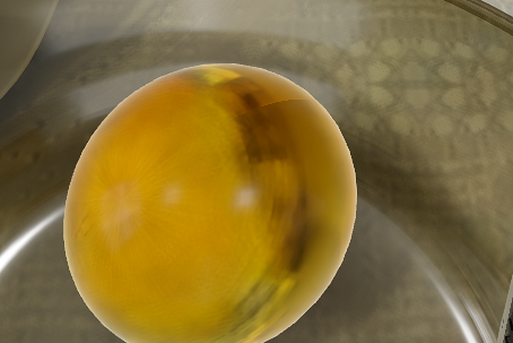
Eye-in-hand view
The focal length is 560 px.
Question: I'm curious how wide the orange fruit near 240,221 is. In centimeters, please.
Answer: 7.4 centimeters wide.

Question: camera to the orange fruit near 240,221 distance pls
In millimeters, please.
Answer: I'd say 117 millimeters.

